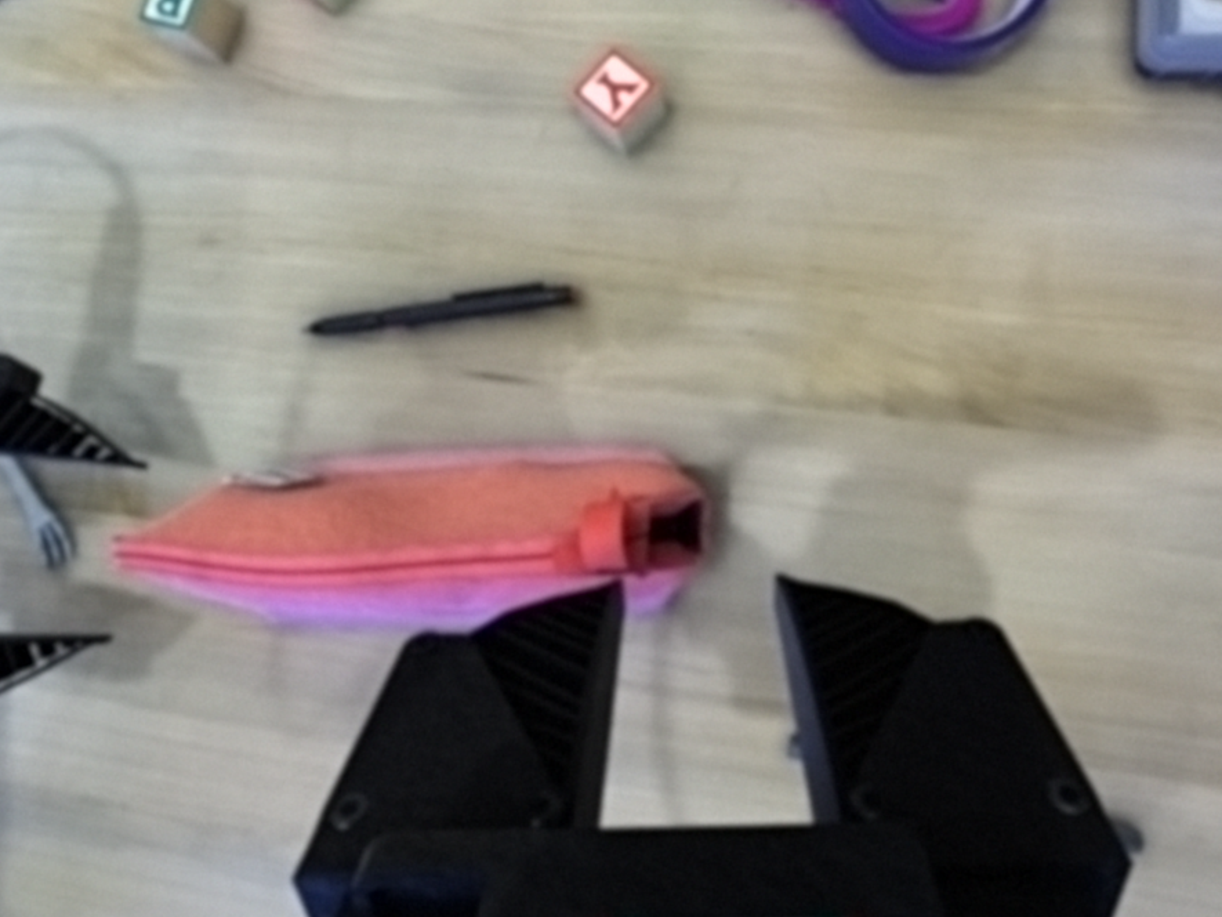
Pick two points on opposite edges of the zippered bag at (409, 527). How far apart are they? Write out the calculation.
Actual span ≈ 8.0 cm
Endpoints: (406, 453), (414, 625)
Span in pixels = √((414 - 406)² + (625 - 453)²) = 172 px
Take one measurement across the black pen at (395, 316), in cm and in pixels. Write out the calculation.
Actual span ≈ 13.3 cm
Endpoints: (295, 331), (554, 293)
Span in pixels = √((554 - 295)² + (331 - 293)²) = 262 px
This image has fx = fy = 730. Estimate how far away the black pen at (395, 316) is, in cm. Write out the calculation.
Depth = focal length · actual span / span in pixels = 730 · 13.3 / 262 = 37.1 cm
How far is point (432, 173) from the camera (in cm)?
36.7
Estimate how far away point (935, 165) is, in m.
0.34
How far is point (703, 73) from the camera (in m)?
0.35
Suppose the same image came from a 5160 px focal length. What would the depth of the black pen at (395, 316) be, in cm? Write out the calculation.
Depth = focal length · actual span / span in pixels = 5160 · 13.3 / 262 = 261.9 cm
